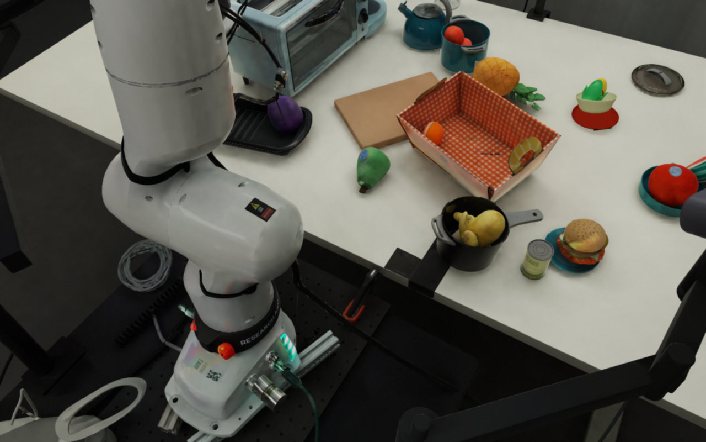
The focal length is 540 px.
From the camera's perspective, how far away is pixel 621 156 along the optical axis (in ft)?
3.654

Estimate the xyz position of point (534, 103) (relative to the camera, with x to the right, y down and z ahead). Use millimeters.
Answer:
(400, -259, 1193)

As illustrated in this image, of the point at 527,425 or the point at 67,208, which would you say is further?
the point at 67,208

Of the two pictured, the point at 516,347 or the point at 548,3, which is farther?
the point at 548,3

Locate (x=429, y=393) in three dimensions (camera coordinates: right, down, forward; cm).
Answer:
(12.4, 27.9, 87.8)

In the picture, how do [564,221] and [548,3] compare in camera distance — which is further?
[548,3]

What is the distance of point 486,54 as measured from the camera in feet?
4.225

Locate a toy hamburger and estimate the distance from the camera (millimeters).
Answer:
(592,243), 907 millimeters

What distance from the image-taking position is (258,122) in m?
1.224

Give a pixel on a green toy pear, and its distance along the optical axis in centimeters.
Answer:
[369, 159], 105.8 centimeters

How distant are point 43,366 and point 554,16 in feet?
5.960

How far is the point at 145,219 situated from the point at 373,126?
67.3cm

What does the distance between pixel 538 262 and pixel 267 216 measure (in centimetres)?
52.4

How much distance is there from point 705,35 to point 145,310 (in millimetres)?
1876

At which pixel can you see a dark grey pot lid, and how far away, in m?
(655, 77), 1.246 m

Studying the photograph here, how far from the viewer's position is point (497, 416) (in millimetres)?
413

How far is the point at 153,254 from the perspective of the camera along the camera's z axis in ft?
3.540

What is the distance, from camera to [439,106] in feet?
3.719

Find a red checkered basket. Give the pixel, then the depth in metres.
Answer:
[489,132], 1.138 metres

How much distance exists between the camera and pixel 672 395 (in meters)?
0.804

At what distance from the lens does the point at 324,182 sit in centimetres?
110.5
